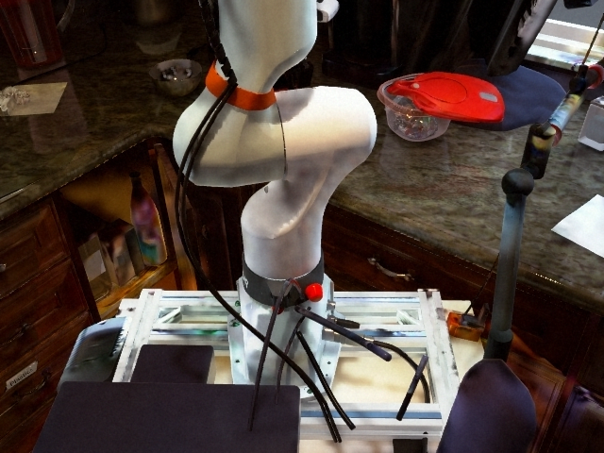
Find the depth of the bottle near (147, 219). Report lengths in cm. Answer: 161
What is the depth value of pixel (454, 58)? Report lengths in cm. Answer: 141
Which of pixel (71, 155) and pixel (377, 3) is at the front, depth-wise? Answer: pixel (71, 155)
Tell me the distance between the camera and the red plastic lid near (461, 101). Report lengths in cm. Answer: 119
